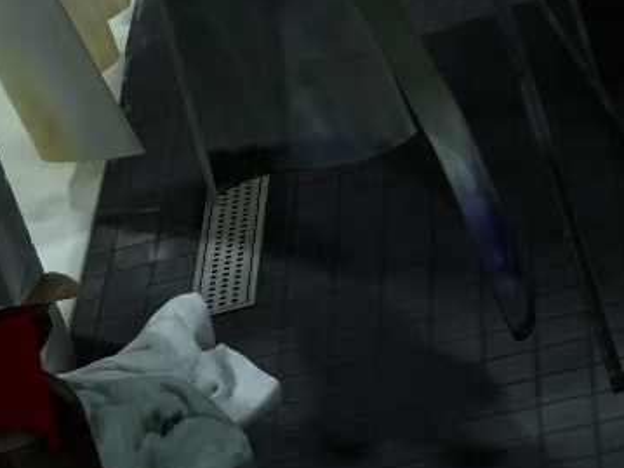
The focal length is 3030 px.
Tell me the distance from the camera to the spot at <593, 234>. (in feet)

9.9

what is distance of the spot at <115, 434> to the camera
(in feet)

9.3

From the camera's point of view, is the spot at <197, 33> or the spot at <251, 265> farther away?

spot at <251, 265>

